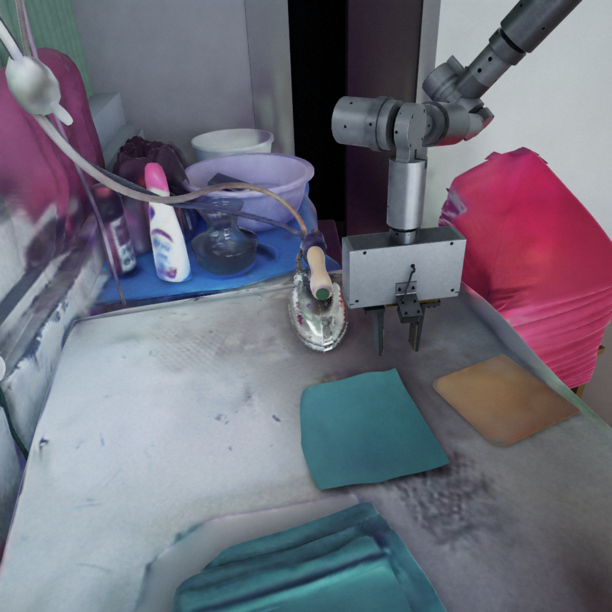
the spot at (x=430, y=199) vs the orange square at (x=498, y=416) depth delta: 1799 mm
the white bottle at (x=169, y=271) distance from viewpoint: 1151 mm
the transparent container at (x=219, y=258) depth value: 1122 mm
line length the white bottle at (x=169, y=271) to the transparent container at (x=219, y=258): 124 mm
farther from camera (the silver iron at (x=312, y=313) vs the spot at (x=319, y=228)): the spot at (x=319, y=228)
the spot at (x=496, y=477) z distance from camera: 644 mm
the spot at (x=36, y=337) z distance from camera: 878 mm
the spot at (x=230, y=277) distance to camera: 1179 mm
